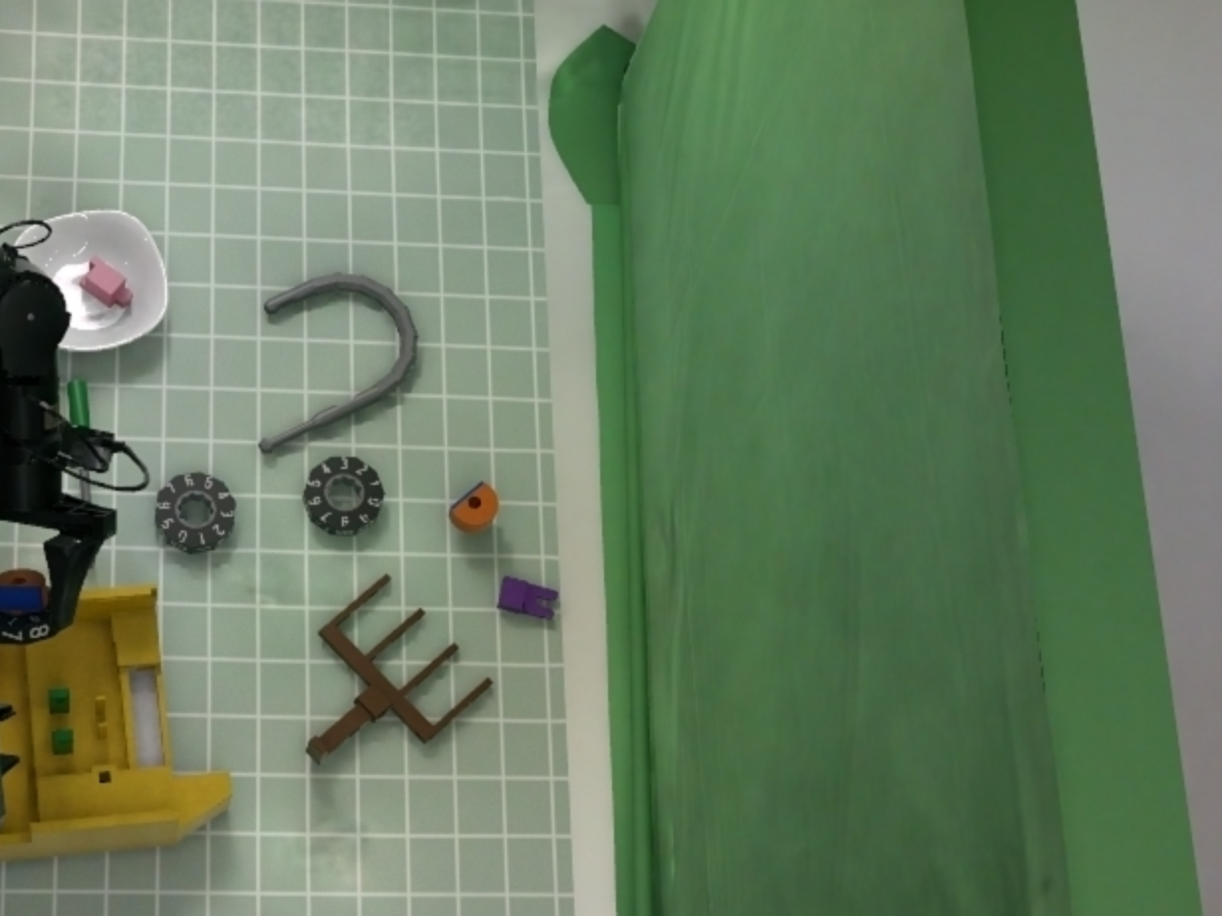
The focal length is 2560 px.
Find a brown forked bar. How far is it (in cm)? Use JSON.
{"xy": [384, 700], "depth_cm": 206.0}
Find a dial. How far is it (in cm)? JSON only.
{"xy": [34, 630], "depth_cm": 185.6}
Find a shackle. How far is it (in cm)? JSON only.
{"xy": [295, 293], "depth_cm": 217.1}
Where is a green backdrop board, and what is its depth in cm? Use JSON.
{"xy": [867, 821], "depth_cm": 150.4}
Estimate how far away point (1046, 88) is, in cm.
138.1
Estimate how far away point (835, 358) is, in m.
1.601
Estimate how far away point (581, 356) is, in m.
2.208
